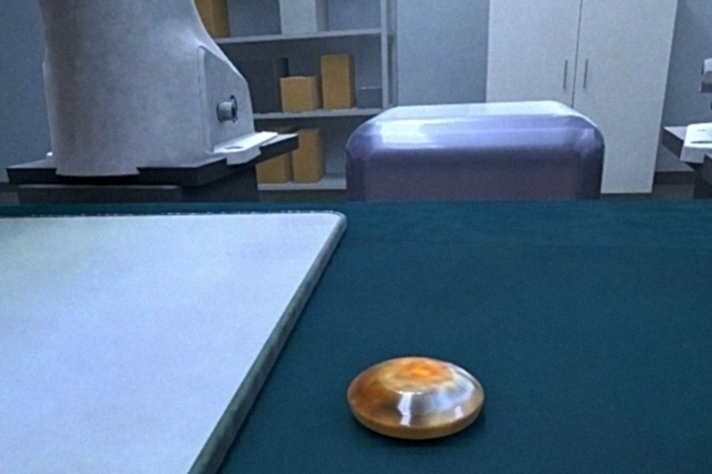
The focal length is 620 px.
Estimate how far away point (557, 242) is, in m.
0.260
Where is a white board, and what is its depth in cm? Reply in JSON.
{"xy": [111, 400], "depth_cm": 14.0}
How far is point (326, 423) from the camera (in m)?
0.137
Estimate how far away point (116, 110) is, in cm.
44.8
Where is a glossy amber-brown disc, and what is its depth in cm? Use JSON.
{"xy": [434, 402], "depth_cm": 12.7}
